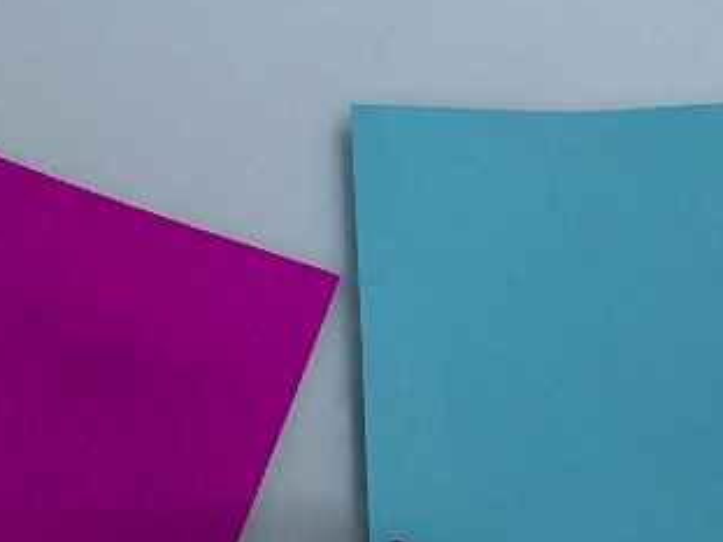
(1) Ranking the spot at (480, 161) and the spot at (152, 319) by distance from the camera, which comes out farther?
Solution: spot at (480, 161)
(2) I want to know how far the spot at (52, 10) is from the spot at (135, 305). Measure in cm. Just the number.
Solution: 22.6
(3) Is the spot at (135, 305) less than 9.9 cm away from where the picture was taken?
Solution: no
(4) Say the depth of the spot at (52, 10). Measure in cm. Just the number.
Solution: 25.4
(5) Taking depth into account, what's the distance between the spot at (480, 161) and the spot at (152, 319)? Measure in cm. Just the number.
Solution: 14.9
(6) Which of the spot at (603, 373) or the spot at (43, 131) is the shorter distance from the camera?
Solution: spot at (603, 373)
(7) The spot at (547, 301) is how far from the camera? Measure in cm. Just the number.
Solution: 18.3
